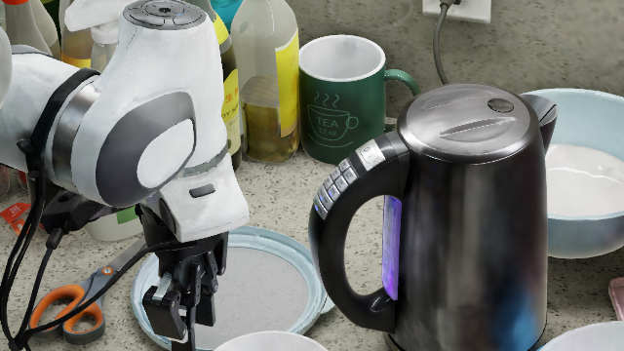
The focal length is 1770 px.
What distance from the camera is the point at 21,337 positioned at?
1538 millimetres

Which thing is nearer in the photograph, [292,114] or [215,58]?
[215,58]

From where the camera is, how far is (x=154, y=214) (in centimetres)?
152.5

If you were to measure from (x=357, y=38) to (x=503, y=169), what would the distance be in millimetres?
439

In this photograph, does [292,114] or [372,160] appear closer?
[372,160]

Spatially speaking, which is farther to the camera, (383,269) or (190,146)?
(383,269)

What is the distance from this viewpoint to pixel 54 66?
1431 millimetres

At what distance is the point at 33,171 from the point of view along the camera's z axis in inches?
55.23

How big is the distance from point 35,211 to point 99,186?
6.5 centimetres

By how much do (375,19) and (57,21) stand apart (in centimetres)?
35.5

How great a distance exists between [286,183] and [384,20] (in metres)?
0.202

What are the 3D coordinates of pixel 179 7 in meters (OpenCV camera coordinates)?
(-0.108, -0.137, 1.445)

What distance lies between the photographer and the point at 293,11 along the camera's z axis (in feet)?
6.265

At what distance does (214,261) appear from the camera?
1.614 meters

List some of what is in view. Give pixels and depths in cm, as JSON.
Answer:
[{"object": "bottle", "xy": [258, 42], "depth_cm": 179.4}, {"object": "electric kettle", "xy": [441, 179], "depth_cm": 149.4}]

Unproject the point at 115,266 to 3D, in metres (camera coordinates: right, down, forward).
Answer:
(-0.194, 0.090, 1.751)

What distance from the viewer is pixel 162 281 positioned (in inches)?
61.24

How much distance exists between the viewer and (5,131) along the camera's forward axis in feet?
4.652
